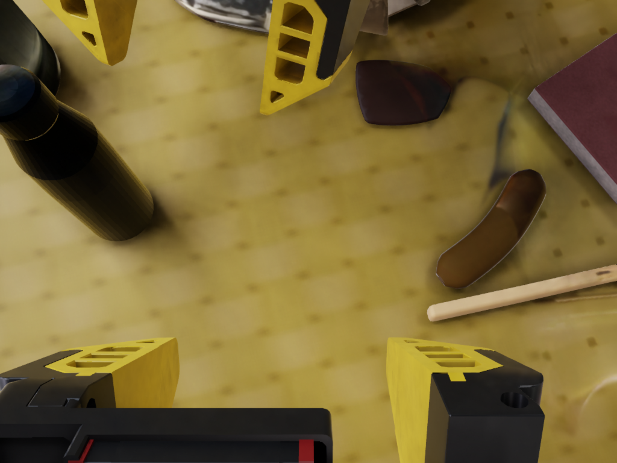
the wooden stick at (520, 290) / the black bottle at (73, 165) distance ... 0.206 m
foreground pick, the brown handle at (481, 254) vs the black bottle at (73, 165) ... The black bottle
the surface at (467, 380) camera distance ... 0.144 m
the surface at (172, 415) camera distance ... 0.124 m
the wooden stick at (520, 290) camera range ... 0.303 m
